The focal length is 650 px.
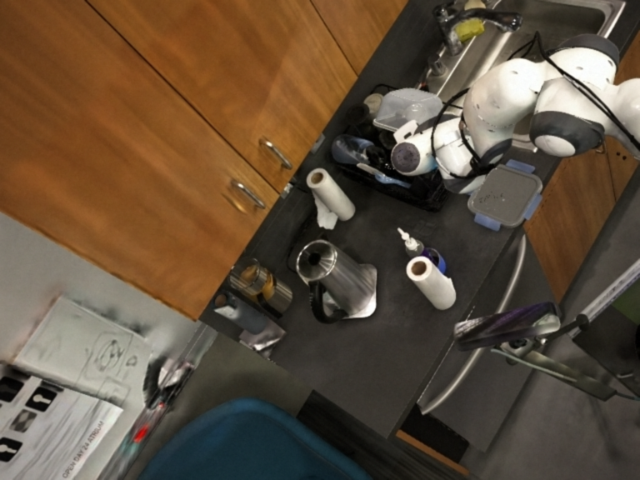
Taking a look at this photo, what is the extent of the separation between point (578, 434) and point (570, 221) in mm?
749

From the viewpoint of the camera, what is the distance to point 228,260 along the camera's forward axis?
1455mm

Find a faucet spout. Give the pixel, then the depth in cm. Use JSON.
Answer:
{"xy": [502, 23], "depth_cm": 184.7}

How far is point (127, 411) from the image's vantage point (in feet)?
6.63

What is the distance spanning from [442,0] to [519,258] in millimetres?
952

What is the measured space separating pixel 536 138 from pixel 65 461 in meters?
1.57

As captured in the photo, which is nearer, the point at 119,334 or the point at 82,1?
the point at 82,1

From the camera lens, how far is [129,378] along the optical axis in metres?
1.98

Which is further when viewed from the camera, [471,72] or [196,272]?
[471,72]

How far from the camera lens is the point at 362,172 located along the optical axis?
2.06 meters

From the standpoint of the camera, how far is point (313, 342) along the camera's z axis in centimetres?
188.5

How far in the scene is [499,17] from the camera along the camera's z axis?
1.85 meters

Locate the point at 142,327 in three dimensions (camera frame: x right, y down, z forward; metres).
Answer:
(-0.526, 0.261, 1.944)

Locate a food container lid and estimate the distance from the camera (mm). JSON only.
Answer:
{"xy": [496, 203], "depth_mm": 1805}

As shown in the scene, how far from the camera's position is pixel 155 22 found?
1.12m

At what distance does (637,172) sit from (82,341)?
2132mm

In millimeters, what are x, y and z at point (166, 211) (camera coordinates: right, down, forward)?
(-300, -56, 1278)

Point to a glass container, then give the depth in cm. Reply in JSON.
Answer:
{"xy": [256, 287], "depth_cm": 183.9}

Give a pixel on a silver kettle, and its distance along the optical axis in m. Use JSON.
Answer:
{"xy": [353, 282], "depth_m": 1.759}

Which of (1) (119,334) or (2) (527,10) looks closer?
(1) (119,334)

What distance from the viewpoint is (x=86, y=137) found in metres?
1.10
